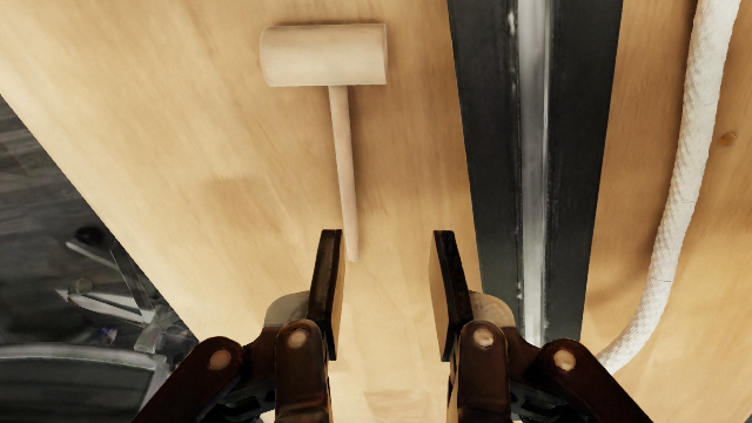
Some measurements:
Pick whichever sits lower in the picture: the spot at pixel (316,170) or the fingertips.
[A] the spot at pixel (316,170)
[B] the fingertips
B
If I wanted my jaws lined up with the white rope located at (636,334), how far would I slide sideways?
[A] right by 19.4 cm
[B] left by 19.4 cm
A
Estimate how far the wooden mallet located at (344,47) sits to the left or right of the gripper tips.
Left by 1.9 cm.
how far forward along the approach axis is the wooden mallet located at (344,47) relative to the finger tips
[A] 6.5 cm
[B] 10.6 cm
B
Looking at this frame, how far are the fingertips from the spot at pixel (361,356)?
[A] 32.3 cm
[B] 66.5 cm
A
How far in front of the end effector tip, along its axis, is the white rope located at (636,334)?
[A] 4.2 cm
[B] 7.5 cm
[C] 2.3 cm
B
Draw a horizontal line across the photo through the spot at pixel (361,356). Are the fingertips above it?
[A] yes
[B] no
A
